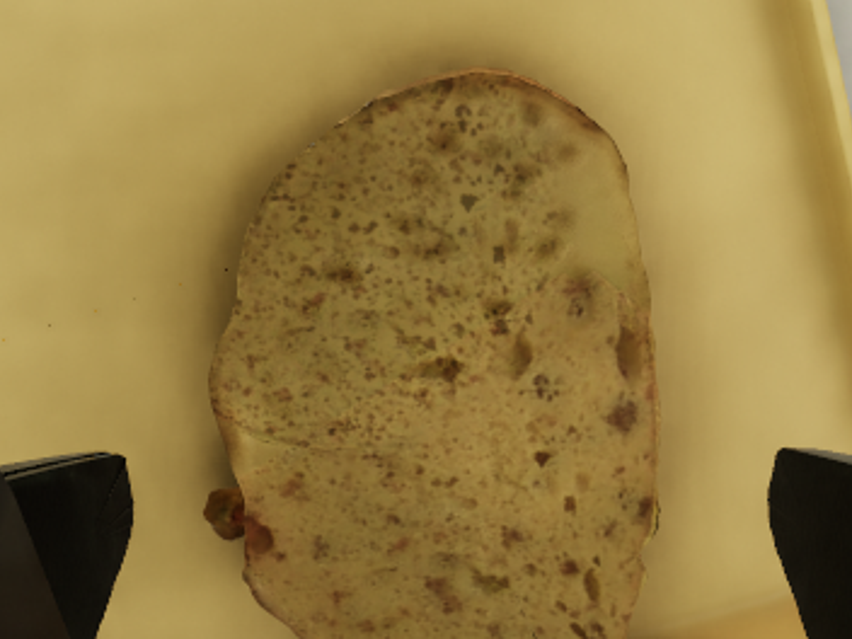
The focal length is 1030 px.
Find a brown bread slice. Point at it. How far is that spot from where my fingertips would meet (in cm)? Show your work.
Where the fingertips would meet: pixel (454, 434), depth ≈ 14.0 cm
Brown bread slice: pixel (502, 272), depth ≈ 17.4 cm
Ahead = object depth − fingertip depth = 17.4 − 14.0 = 3.4 cm
Right of the fingertips ≈ 0.8 cm
Down from the fingertips ≈ -2.1 cm
Distance = √(ahead² + right² + down²) = √(3.4² + 0.8² + (-2.1)²) = 4.1 cm
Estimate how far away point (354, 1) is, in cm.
18.2
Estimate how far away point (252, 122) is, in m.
0.19
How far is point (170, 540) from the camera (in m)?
0.21
